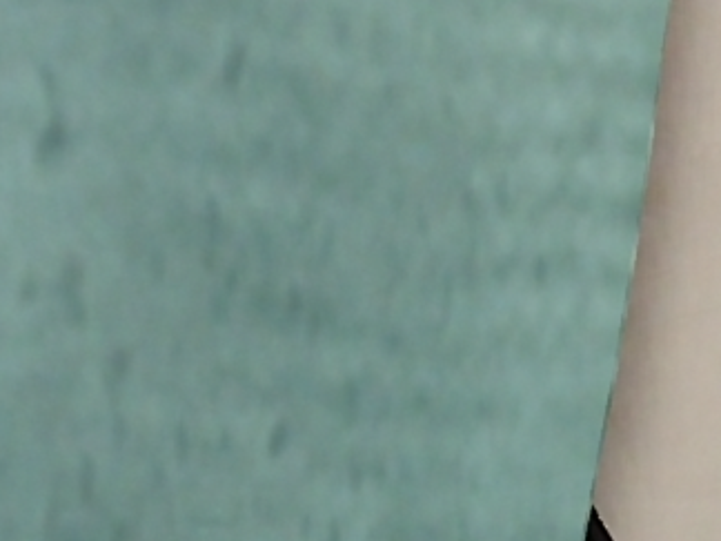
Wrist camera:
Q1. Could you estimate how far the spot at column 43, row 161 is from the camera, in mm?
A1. 97

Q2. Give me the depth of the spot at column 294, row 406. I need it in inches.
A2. 3.9

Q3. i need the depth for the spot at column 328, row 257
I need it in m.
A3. 0.099

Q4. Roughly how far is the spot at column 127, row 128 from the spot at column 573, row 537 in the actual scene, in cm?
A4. 4.0

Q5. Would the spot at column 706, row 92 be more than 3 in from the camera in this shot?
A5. Yes

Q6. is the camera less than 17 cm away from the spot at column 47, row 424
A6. Yes

